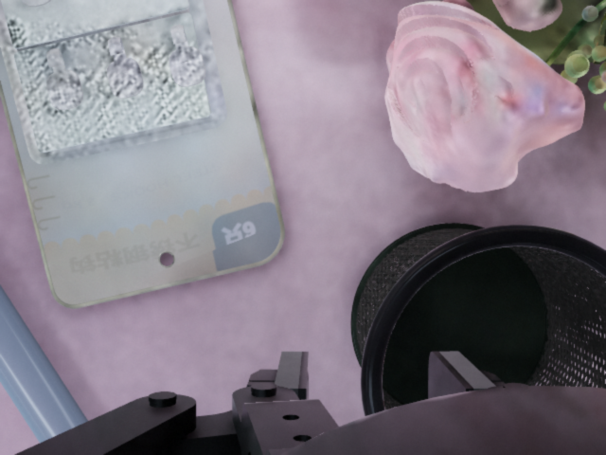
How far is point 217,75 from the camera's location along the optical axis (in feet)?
0.959

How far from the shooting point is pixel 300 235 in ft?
0.977

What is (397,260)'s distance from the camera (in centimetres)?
26.5

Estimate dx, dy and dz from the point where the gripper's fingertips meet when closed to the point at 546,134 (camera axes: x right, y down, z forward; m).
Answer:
(0.059, -0.071, 0.046)

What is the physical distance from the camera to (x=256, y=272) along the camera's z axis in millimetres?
298

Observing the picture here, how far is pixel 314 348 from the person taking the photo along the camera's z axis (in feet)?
0.983

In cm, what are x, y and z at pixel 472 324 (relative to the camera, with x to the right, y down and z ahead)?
(7.1, 4.1, 29.5)

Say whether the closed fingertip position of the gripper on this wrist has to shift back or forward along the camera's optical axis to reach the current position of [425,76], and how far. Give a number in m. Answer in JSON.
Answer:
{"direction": "forward", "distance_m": 0.036}

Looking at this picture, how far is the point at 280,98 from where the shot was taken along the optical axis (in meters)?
0.295

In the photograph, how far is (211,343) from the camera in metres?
0.300

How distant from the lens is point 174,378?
30.0 cm

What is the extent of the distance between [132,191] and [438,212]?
0.423 ft

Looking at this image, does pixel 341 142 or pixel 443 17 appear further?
pixel 341 142

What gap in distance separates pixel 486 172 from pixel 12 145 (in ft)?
0.644

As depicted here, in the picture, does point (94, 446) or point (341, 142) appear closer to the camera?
point (94, 446)

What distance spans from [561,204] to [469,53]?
0.400 feet

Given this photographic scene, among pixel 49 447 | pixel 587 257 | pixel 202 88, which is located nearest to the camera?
pixel 49 447

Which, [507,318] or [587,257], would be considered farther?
[507,318]

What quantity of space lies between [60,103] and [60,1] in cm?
4.2

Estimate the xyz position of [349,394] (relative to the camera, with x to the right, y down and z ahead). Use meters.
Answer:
(0.020, 0.071, 0.300)

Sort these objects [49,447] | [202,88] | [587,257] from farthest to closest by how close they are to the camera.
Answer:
[202,88] → [587,257] → [49,447]

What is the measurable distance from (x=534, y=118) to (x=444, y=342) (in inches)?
4.78

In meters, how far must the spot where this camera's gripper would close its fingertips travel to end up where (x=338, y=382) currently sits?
0.130

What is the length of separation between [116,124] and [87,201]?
0.034 metres

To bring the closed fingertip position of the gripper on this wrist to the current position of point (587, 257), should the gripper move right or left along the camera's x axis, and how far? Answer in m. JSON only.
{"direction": "right", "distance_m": 0.064}

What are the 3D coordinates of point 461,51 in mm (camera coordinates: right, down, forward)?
(45, -50, 201)

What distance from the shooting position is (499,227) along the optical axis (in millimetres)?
202
